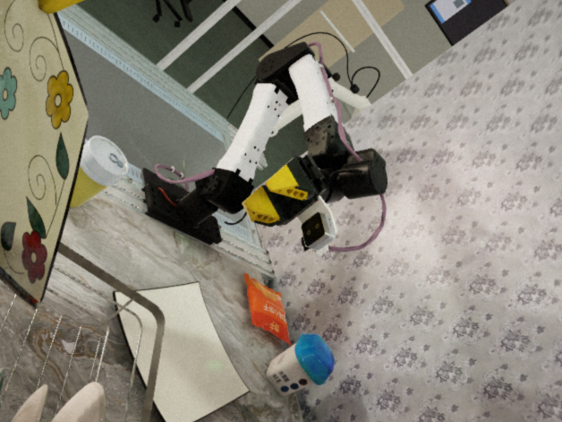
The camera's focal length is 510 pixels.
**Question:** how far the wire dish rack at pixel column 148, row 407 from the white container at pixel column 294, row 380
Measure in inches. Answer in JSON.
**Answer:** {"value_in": 17.8}

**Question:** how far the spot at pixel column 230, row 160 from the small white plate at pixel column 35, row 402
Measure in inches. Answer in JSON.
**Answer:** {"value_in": 25.1}

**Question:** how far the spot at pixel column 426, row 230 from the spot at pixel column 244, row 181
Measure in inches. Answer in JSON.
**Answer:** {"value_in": 15.5}

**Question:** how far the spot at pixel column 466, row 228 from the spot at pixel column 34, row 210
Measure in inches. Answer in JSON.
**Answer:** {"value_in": 32.5}

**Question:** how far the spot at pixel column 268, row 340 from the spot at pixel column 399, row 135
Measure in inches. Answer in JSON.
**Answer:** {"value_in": 21.9}

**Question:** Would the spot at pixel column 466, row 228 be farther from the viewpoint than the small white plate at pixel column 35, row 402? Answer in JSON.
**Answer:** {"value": true}

